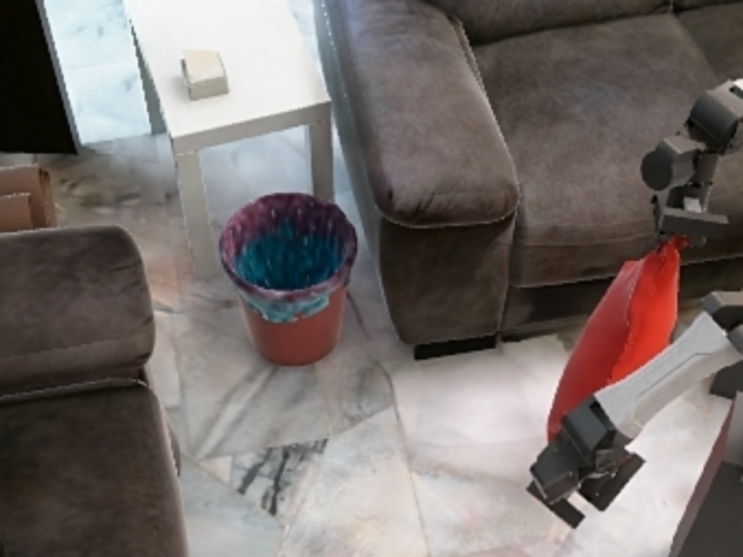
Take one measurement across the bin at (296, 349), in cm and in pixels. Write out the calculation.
True size: about 20.0 cm
Edges: (248, 329), (341, 322)
Size in pixels = sqrt((341 - 248)^2 + (329 - 322)^2) = 93 px
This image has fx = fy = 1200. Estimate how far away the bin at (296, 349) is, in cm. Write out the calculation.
Depth = focal length * true size / size in pixels = 1200 * 20.0 / 93 = 258.1 cm
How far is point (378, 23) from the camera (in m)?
2.39
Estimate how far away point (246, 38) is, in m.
2.57
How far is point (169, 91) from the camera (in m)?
2.48
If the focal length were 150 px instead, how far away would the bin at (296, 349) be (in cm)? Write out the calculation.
Depth = focal length * true size / size in pixels = 150 * 20.0 / 93 = 32.3 cm
